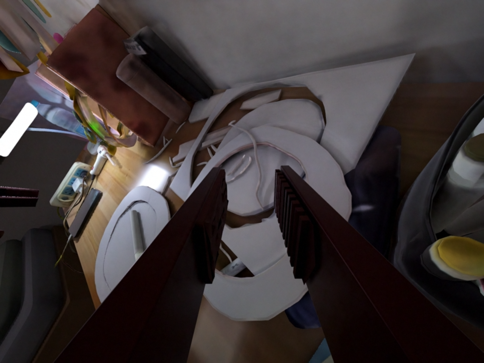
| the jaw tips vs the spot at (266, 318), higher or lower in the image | higher |
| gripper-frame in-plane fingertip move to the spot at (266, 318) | right by 2.0 cm, down by 15.5 cm |
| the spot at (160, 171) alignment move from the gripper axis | left by 22.7 cm, down by 10.7 cm |
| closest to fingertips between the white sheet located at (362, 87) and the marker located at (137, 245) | the white sheet |
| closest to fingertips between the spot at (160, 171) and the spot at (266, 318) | the spot at (266, 318) |
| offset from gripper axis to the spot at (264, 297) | right by 1.9 cm, down by 14.3 cm |
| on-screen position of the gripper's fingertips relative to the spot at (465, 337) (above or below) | above |
